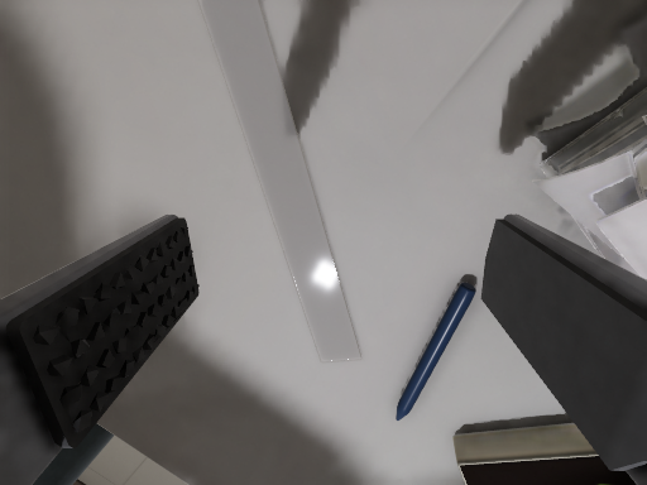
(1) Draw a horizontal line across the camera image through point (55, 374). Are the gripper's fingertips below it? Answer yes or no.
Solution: No.
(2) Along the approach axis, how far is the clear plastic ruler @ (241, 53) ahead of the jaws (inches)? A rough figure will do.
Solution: 3 in in the pointing direction.
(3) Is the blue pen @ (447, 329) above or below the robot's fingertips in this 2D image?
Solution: The blue pen @ (447, 329) appears below the robot's fingertips in the 2D image.
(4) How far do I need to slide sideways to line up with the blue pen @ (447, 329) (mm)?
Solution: About 55 mm right.
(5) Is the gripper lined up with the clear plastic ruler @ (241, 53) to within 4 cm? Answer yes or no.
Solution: No
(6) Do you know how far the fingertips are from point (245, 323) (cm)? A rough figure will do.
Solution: 12 cm, roughly.
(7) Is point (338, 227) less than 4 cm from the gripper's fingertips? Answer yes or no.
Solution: No
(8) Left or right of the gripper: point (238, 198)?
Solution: The answer is left.
